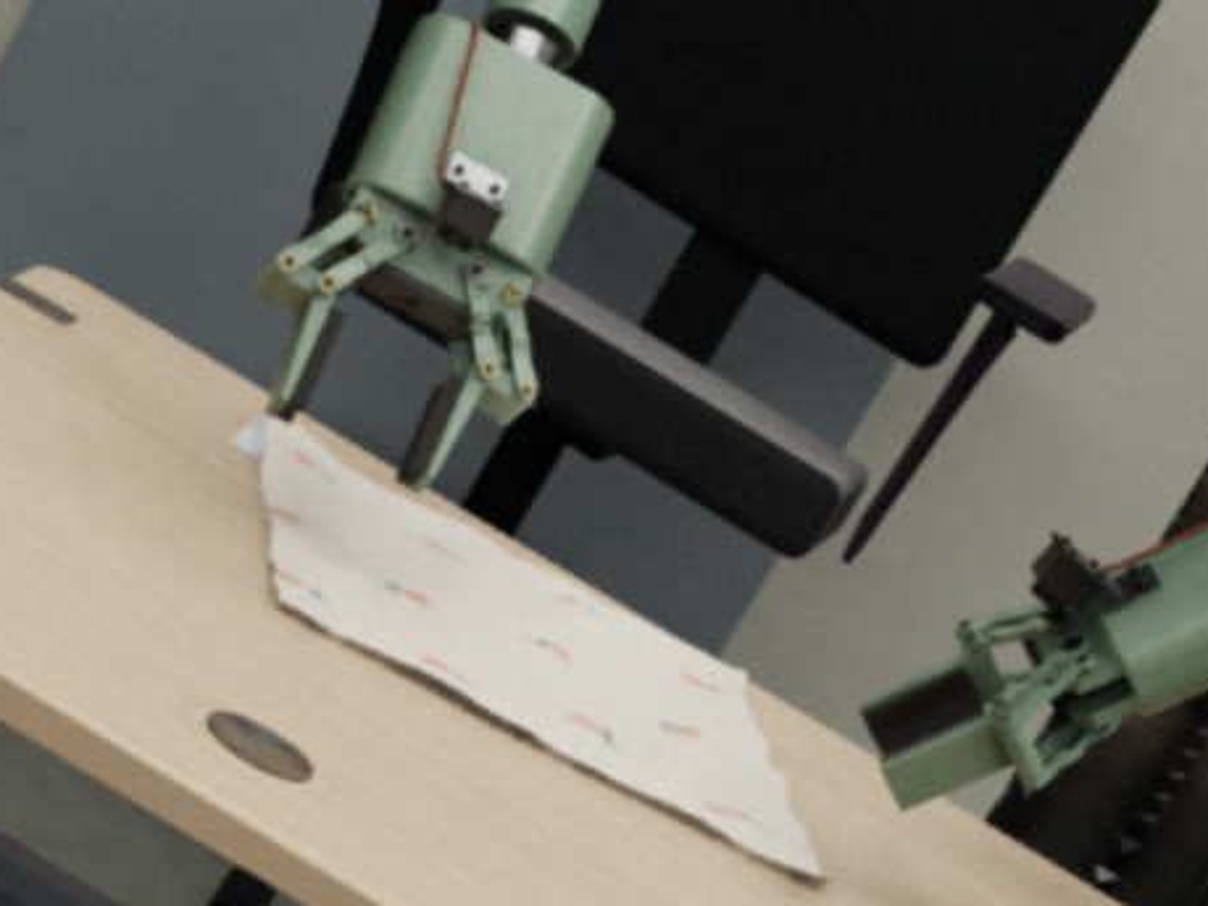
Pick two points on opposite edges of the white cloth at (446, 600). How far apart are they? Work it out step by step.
Physical size ≈ 27.4 cm
Edges: (263, 499), (786, 789)
Size in the image = sqrt((786 - 263)^2 + (789 - 499)^2) = 598 px
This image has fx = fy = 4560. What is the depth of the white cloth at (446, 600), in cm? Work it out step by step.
Depth = focal length * physical size / size in the image = 4560 * 27.4 / 598 = 208.9 cm
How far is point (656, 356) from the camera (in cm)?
374.4
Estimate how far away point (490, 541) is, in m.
2.220
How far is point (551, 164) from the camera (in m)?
2.029
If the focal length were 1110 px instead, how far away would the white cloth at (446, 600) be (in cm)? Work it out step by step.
Depth = focal length * physical size / size in the image = 1110 * 27.4 / 598 = 50.9 cm
